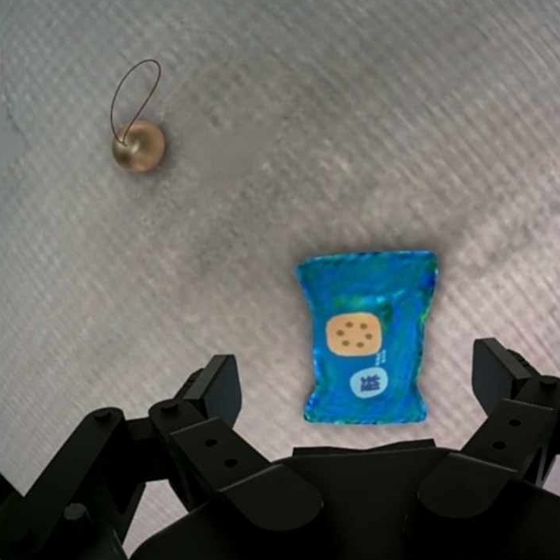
<question>Operator question: is the blue wrapped snack packet at [382, 370] on the right of the gripper?</question>
<answer>yes</answer>
<question>Operator question: is the small gold bell at [145, 151] on the right of the gripper?</question>
<answer>no</answer>
<question>Operator question: is pixel [417, 264] on the right of the gripper?</question>
<answer>yes</answer>
<question>Operator question: is pixel [157, 155] on the right of the gripper?</question>
<answer>no</answer>
<question>What is the forward (approach-axis) distance from the jaw tips to the small gold bell at [145, 151], in cm? Reply in plain English.</question>
<answer>I'd say 7.0 cm.</answer>
<question>Is pixel [350, 407] within a radius of 5 cm around the gripper fingertips?</question>
<answer>no</answer>
